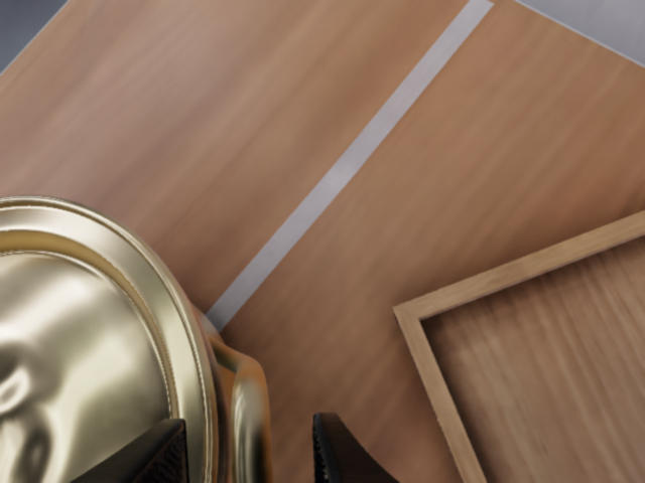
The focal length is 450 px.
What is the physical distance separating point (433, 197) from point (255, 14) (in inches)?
5.85

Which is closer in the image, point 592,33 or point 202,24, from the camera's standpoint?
point 592,33

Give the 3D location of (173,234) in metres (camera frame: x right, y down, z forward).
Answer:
(-0.077, -0.003, 0.230)

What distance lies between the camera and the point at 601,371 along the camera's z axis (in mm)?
167

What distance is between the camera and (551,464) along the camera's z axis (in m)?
0.163

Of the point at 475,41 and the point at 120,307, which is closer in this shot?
the point at 120,307

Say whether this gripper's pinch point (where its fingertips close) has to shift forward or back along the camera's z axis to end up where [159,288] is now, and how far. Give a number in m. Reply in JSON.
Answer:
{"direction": "forward", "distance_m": 0.030}

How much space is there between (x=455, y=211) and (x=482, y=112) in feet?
0.168

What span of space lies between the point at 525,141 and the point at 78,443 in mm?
209

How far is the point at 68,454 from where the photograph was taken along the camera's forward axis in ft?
0.429

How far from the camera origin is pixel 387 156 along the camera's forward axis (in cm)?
21.6

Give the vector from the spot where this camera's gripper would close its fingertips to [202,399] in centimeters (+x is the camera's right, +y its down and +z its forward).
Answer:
(-1.7, -0.6, 1.5)

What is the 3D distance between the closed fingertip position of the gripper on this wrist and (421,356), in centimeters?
7.8

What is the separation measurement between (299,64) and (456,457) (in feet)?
0.652

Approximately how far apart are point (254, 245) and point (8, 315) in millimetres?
103

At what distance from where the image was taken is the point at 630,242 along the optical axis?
0.576 feet

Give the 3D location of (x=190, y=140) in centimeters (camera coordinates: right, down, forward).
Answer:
(-7.1, -5.5, 24.2)

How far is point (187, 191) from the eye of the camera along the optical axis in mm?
234

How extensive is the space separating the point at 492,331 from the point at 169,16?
24.9 cm

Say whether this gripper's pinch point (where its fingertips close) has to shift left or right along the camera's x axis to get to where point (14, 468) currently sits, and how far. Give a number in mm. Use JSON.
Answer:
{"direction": "left", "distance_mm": 74}

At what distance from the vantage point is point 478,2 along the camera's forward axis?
0.226 meters

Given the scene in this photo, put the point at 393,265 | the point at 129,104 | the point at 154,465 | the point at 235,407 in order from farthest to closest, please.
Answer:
the point at 129,104, the point at 393,265, the point at 235,407, the point at 154,465

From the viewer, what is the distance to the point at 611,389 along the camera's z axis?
6.49 inches

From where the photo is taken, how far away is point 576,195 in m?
0.194

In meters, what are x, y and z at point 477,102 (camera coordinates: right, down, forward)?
(0.074, -0.067, 0.214)

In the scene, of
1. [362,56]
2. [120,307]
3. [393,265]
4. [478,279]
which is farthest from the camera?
[362,56]
